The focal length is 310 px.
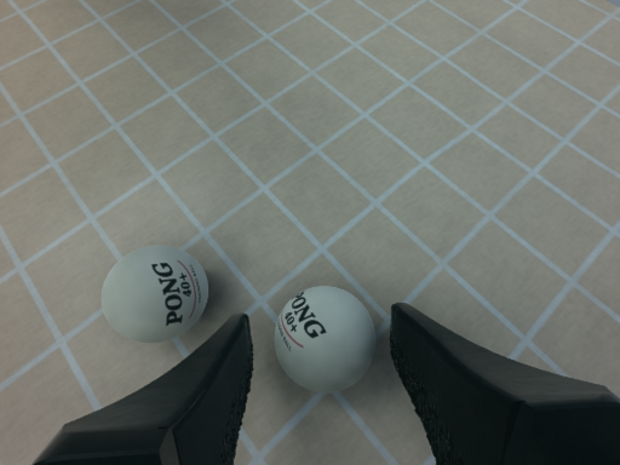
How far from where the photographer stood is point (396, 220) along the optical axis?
16.5cm

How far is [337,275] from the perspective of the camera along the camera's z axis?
0.154m

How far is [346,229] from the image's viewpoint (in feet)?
0.535

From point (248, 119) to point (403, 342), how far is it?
0.154m

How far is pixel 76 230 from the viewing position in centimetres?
16.3

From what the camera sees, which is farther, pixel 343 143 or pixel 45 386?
pixel 343 143

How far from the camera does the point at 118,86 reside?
7.93 inches

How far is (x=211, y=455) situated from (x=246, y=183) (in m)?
0.130

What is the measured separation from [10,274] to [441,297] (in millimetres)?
214

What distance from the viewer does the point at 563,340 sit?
14.2 centimetres

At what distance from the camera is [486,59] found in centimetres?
21.1

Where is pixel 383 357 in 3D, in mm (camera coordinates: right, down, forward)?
(33, 57, 139)

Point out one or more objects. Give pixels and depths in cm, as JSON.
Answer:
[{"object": "white table tennis ball", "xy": [339, 322], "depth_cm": 10.7}]

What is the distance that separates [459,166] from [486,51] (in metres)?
0.101

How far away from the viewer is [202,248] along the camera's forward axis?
0.159 m

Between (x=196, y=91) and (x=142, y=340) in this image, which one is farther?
(x=196, y=91)

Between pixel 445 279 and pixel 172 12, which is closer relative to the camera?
pixel 445 279

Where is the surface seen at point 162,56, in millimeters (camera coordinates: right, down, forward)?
(-101, -121, 212)
